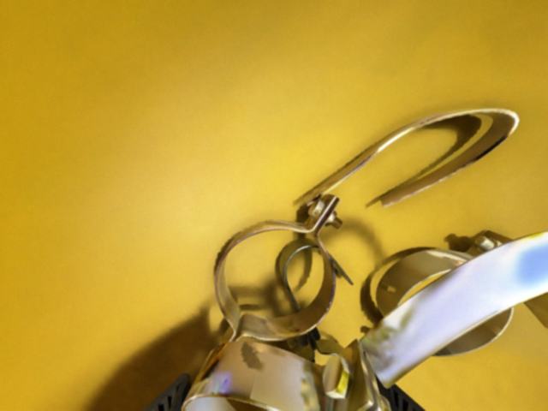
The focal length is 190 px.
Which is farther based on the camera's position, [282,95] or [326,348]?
[326,348]

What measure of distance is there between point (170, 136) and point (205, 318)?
120 mm

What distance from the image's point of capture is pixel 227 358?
72 millimetres

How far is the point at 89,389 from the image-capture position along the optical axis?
9.0 centimetres

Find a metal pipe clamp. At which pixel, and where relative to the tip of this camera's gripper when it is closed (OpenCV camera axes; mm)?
(294,384), offset (4, -19, -28)

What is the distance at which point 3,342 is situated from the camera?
0.206 ft

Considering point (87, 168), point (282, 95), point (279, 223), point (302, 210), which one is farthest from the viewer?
point (302, 210)

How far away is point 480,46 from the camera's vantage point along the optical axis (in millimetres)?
80

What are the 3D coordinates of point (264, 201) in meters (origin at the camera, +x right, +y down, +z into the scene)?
(-0.006, -0.002, 0.121)

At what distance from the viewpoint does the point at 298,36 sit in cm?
6.9

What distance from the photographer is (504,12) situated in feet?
0.23

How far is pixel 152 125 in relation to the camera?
2.64 inches

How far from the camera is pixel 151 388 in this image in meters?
0.11

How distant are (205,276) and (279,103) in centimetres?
11.0

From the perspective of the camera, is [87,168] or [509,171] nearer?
[87,168]

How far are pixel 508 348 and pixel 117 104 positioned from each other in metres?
0.27

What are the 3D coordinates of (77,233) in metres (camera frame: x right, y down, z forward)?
(-0.070, 0.010, 0.069)

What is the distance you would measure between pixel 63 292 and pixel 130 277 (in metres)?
0.02
